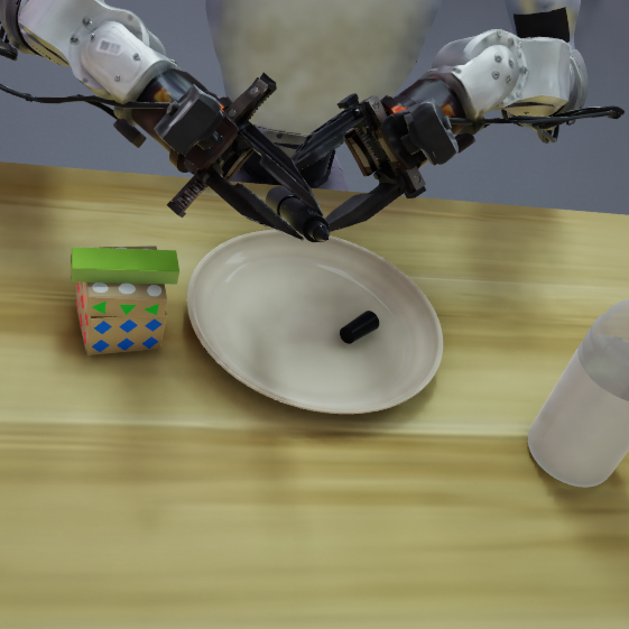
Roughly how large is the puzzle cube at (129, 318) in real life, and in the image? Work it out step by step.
True span ≈ 6.5 cm
Edges: (78, 318), (165, 318)
Span in pixels = 165 - 78 = 87 px
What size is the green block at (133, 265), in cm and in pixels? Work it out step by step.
True span ≈ 7.3 cm
Edges: (70, 264), (179, 267)
Span in pixels = sqrt((179 - 70)^2 + (267 - 264)^2) = 109 px
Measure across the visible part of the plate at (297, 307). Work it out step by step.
True span ≈ 19.6 cm
Edges: (189, 279), (439, 363)
Span in pixels = sqrt((439 - 189)^2 + (363 - 279)^2) = 264 px
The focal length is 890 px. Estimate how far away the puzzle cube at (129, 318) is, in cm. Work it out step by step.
Distance = focal length * true span / span in pixels = 890 * 6.5 / 87 = 66.5 cm
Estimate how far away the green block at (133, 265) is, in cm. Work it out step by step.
Distance = focal length * true span / span in pixels = 890 * 7.3 / 109 = 59.6 cm
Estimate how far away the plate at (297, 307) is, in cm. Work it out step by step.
Distance = focal length * true span / span in pixels = 890 * 19.6 / 264 = 66.1 cm
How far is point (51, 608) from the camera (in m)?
0.48
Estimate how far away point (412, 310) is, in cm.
70.2
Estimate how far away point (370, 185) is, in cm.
229.7
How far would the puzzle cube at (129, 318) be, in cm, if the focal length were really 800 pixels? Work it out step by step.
Distance = focal length * true span / span in pixels = 800 * 6.5 / 87 = 59.8 cm
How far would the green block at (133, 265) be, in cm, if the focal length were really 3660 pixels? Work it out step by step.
Distance = focal length * true span / span in pixels = 3660 * 7.3 / 109 = 245.1 cm
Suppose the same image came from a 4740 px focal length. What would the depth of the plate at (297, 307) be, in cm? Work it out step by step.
Distance = focal length * true span / span in pixels = 4740 * 19.6 / 264 = 351.9 cm
